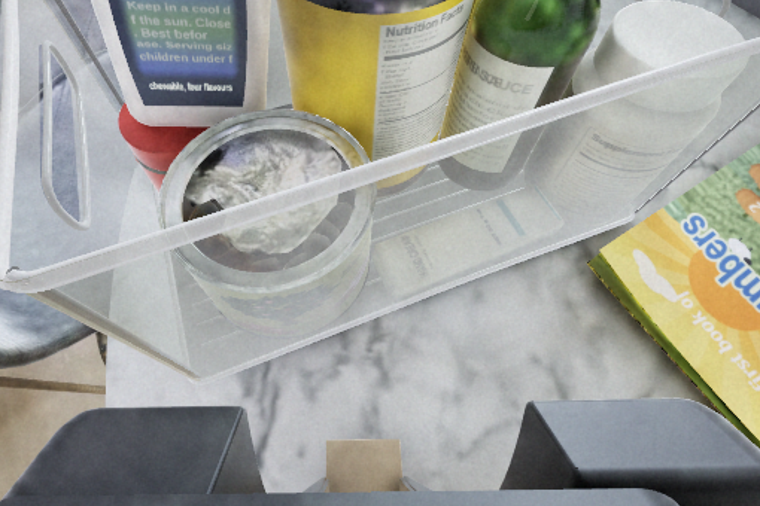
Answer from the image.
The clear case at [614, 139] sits 139 millimeters from the gripper's fingertips.
